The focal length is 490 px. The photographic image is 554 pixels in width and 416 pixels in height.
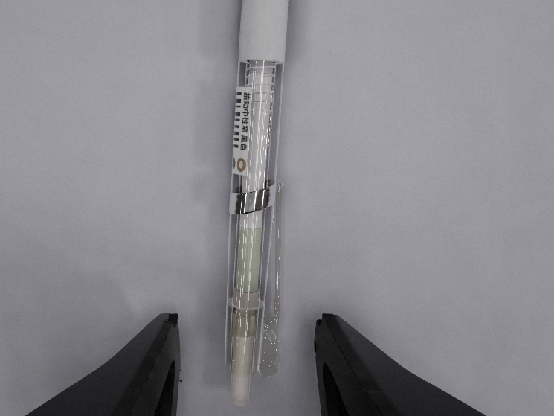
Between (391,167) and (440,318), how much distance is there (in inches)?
1.82

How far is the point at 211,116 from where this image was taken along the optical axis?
0.129 meters

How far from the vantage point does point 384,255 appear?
13.9cm

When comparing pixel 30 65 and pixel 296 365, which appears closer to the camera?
pixel 30 65

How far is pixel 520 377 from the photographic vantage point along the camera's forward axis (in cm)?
14.9

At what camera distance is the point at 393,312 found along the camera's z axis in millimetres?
143

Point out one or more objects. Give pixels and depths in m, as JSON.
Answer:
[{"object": "clear pen", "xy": [248, 251], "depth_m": 0.125}]

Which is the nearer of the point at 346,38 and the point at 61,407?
the point at 61,407

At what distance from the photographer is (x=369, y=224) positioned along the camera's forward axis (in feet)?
0.450

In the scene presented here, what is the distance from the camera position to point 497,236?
5.52 inches

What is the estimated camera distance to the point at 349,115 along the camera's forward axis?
13.1 cm

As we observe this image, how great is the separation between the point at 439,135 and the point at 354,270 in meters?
0.043

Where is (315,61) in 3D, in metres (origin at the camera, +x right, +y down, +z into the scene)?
(0.010, -0.038, 0.128)

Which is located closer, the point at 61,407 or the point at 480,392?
the point at 61,407

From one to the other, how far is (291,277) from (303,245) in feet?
0.033

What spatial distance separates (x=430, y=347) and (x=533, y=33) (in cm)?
8.9

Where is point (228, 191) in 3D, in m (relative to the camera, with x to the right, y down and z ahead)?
(-0.013, -0.004, 0.133)

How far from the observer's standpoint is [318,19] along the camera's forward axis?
0.413 ft
